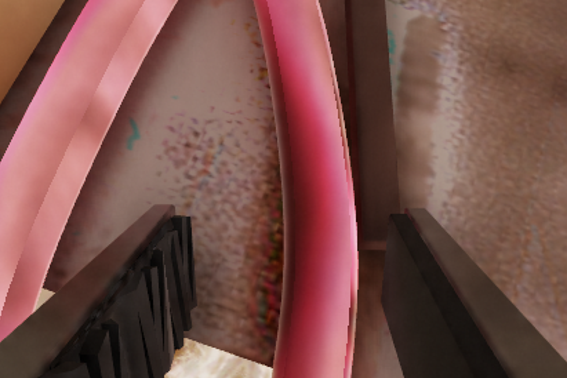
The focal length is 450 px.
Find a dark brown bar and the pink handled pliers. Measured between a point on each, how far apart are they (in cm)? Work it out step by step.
Dark brown bar: pixel (367, 58), depth ≈ 11.0 cm
Pink handled pliers: pixel (61, 134), depth ≈ 9.4 cm
Offset across the image ≈ 6.9 cm
Depth offset = 11.0 − 9.4 = 1.6 cm
Straight-line distance = √(offset across the image² + depth offset²) = √(6.9² + 1.6²) = 7.1 cm
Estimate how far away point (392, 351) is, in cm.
10.3
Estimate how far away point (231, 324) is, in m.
0.10
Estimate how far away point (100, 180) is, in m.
0.11
